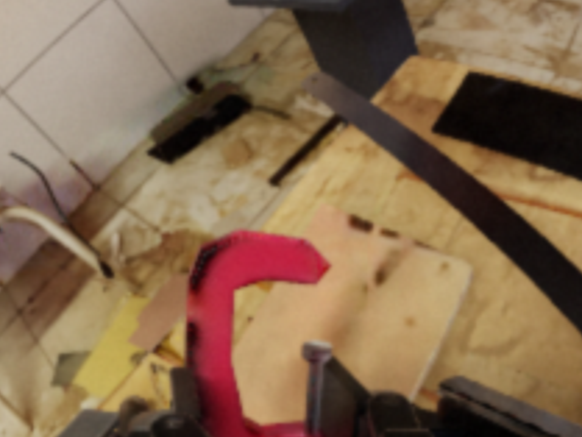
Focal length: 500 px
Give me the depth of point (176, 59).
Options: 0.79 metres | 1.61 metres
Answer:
1.61 metres
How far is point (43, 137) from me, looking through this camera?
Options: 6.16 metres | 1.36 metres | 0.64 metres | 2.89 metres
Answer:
1.36 metres
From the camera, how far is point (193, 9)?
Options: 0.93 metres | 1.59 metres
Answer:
1.59 metres
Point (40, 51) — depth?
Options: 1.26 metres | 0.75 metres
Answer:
1.26 metres
